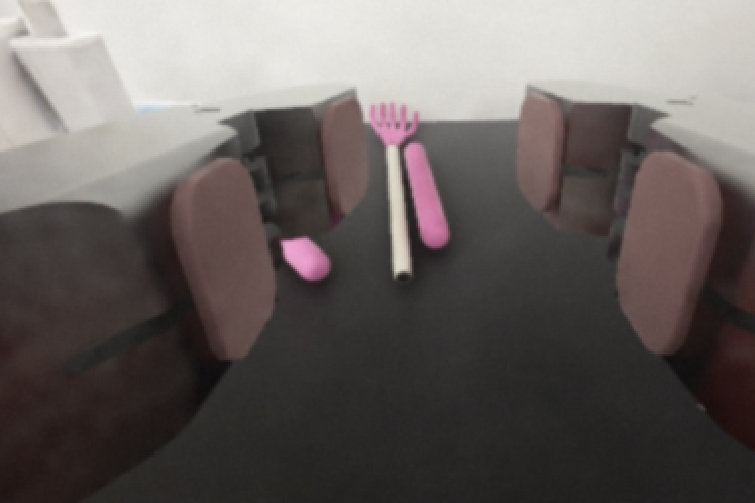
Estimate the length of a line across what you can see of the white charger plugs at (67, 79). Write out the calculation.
True span ≈ 4.5 cm
Edge pixels: (38, 94), (110, 58)
Apparent span = √((110 - 38)² + (94 - 58)²) = 80 px
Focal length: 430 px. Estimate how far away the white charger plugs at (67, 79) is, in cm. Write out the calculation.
Depth = focal length · true span / apparent span = 430 · 4.5 / 80 = 24.2 cm
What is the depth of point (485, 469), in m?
0.13
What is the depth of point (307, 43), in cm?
35.8
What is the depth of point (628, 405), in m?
0.14
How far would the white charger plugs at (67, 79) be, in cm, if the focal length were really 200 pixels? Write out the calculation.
Depth = focal length · true span / apparent span = 200 · 4.5 / 80 = 11.2 cm
